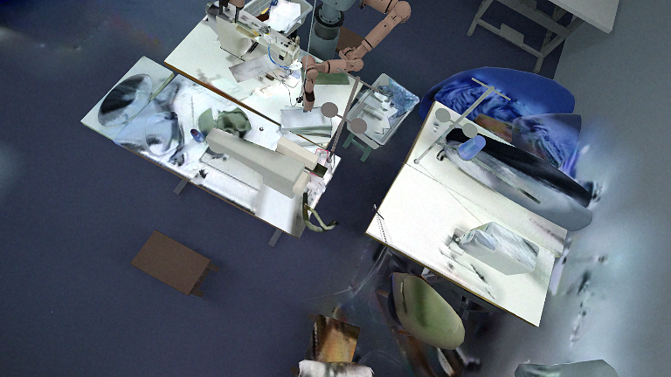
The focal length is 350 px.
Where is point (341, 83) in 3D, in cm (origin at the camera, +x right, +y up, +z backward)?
(3.6, 66.3, -219.7)

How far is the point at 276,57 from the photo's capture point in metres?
2.17

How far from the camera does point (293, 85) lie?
2131 millimetres

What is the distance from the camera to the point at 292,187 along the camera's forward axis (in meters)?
1.72

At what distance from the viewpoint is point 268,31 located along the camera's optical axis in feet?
6.35

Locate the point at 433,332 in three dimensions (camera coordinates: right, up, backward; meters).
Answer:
(0.522, -0.767, -1.851)

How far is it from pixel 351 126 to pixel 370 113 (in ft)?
3.19

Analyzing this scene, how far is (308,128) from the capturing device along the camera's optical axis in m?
2.04

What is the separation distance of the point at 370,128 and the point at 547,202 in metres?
1.19

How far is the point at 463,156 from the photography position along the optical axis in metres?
1.82

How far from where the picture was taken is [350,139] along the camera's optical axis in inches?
106.63

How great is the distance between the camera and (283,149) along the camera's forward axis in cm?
167.4

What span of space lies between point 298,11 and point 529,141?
2022 mm

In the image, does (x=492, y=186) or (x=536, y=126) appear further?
(x=536, y=126)

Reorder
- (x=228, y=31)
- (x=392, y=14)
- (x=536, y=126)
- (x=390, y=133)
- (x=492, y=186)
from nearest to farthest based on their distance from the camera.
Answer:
(x=392, y=14) → (x=228, y=31) → (x=492, y=186) → (x=390, y=133) → (x=536, y=126)

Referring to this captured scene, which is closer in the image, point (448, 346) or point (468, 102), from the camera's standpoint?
point (448, 346)

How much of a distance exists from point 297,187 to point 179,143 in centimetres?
71.5
